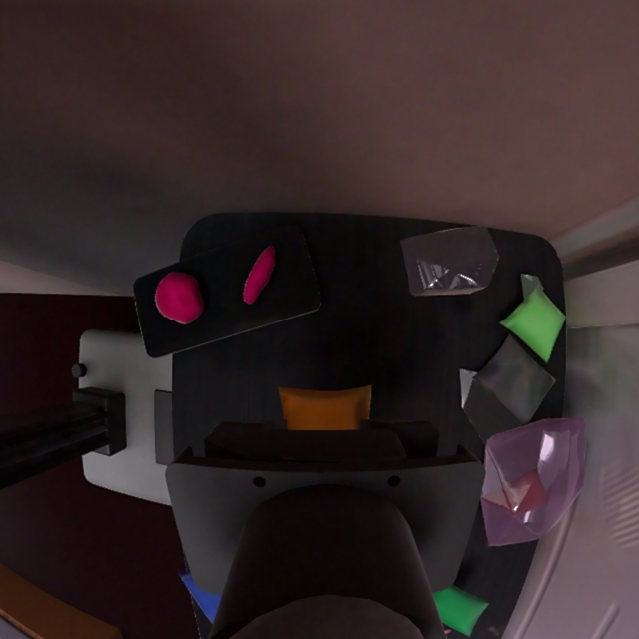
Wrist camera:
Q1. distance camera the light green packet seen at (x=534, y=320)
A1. around 24.3 centimetres

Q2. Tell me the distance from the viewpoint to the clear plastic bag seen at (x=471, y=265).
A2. around 24.0 centimetres

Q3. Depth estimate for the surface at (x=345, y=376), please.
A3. around 26.7 centimetres

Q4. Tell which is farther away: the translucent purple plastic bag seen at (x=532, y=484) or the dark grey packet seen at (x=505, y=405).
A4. the dark grey packet

